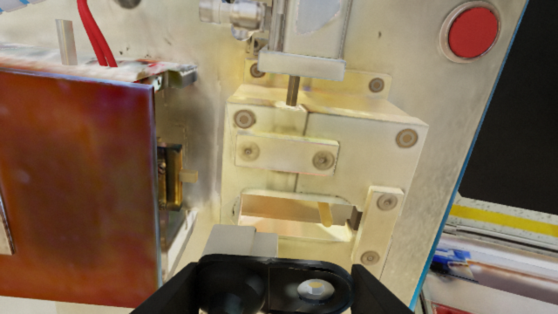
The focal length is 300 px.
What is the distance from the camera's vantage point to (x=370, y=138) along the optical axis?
120 millimetres

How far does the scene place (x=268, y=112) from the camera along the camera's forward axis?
0.117 m

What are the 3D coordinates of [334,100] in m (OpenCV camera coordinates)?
(0.026, -0.027, 0.144)

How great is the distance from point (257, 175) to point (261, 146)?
0.016 m

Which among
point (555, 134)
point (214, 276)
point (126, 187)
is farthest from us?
point (555, 134)

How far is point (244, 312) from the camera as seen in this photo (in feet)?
0.319

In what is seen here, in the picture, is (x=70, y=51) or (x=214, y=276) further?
(x=70, y=51)

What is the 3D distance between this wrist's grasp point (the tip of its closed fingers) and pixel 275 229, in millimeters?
37

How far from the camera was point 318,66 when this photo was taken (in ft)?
0.316

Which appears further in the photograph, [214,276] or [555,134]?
[555,134]

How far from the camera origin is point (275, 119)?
4.63 inches

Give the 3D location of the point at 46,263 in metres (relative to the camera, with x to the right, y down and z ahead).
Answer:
(-0.102, 0.047, 0.132)

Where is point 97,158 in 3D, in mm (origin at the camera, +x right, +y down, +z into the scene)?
(-68, 0, 113)

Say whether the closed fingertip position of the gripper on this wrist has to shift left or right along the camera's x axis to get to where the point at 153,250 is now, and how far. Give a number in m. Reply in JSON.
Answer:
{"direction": "left", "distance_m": 0.053}

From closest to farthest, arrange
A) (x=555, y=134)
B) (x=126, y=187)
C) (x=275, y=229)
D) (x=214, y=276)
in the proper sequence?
(x=214, y=276) → (x=126, y=187) → (x=275, y=229) → (x=555, y=134)

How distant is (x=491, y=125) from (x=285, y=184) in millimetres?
911

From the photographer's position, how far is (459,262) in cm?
110.8

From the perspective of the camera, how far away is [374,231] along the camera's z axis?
0.430 ft

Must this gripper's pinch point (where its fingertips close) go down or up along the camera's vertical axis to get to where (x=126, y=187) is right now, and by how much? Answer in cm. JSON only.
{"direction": "up", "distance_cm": 3.0}

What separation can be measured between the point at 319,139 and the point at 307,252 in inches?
2.23

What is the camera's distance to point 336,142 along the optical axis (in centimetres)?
11.8

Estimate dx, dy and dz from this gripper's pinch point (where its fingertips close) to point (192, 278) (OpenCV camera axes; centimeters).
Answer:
(-2.6, -0.4, -1.1)

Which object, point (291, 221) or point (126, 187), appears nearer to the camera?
point (126, 187)

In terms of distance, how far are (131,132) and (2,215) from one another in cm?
6.9

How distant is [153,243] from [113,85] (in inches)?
2.59

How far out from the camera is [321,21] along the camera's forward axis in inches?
3.66

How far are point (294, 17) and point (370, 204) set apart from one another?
0.079m
